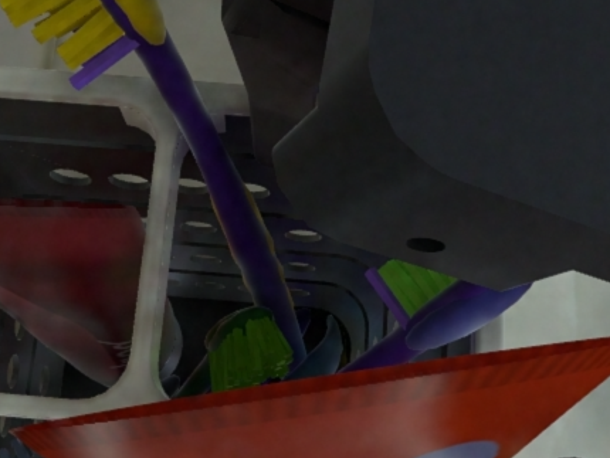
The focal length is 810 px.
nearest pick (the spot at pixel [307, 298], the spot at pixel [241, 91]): spot at pixel [241, 91]
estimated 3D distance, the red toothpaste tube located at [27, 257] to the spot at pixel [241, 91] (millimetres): 47
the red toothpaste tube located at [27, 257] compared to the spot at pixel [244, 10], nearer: spot at pixel [244, 10]
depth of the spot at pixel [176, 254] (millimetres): 218
